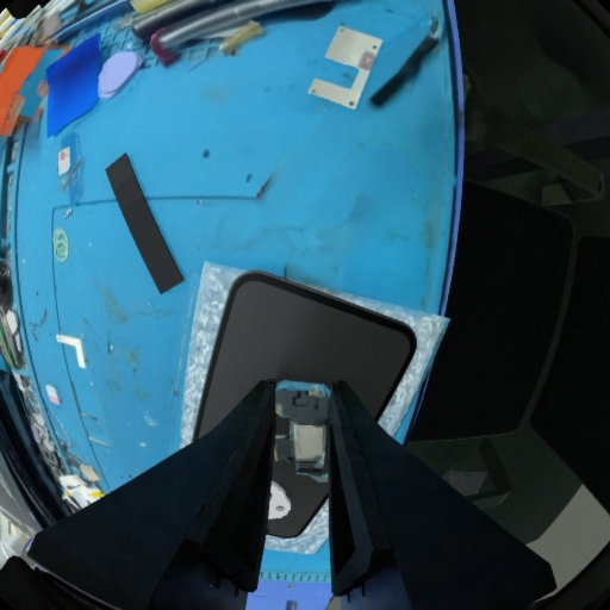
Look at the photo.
- Looking at this photo, what's the depth of the metal shield bracket at (359, 49)?
- ~8.0 cm.
- Estimate the distance between the camera and the bubble wrap bag at (210, 282).
- ~9.9 cm.
- Which is the closer of the two, the spot at (248, 417) or the spot at (363, 366)?
- The spot at (248, 417).
- Which is nearer in depth, the spot at (190, 541) or the black strip at (141, 222)?
- The spot at (190, 541).
- Check which of the spot at (510, 167) and the lavender oval disc at (126, 63) is farther from the camera.
- The spot at (510, 167).
- Checking: how far is the spot at (257, 344) from my camera right now?
- ~10.2 cm.
- If you stretched a string from the lavender oval disc at (126, 63) straight to the bubble wrap bag at (210, 282), how long would it be?
- ~10.9 cm.
